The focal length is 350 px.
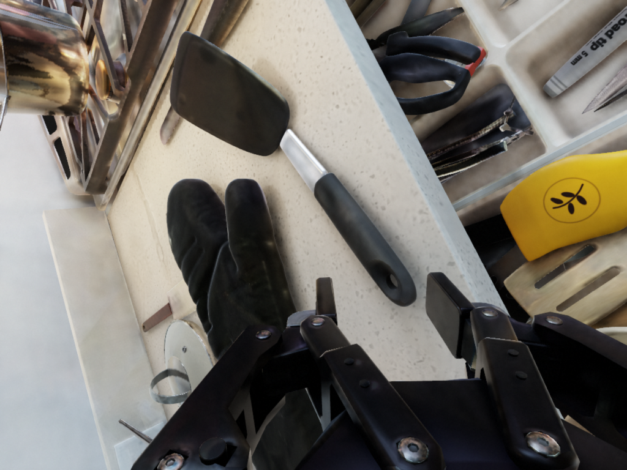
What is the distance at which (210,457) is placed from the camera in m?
0.071

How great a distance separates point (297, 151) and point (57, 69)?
0.437 meters

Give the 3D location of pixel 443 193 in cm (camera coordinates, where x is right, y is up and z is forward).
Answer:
(9.6, 3.1, 25.7)

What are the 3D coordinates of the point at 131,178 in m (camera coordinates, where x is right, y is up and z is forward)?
(-0.317, 0.099, 0.607)

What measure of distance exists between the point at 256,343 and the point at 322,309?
31 mm

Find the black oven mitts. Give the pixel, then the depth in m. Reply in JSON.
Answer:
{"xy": [241, 253], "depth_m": 0.320}

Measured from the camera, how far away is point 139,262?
0.638 m

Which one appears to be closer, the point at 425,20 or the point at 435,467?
the point at 435,467

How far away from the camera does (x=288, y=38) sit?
302mm

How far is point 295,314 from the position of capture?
0.449ft

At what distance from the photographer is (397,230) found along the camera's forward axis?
0.252 metres

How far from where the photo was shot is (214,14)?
34.6 centimetres

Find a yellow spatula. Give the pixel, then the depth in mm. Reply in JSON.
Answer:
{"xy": [557, 188], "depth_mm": 264}

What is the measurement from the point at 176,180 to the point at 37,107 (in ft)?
0.819

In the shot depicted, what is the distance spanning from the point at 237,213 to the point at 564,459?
0.286 m

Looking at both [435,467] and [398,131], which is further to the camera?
[398,131]

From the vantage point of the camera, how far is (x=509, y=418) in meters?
0.073

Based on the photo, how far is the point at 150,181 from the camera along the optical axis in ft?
1.808

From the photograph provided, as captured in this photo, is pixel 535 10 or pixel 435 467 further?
pixel 535 10

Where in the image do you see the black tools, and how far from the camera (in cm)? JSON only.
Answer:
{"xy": [416, 64], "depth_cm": 32.2}

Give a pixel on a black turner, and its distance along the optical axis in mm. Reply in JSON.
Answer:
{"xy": [261, 114], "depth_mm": 313}
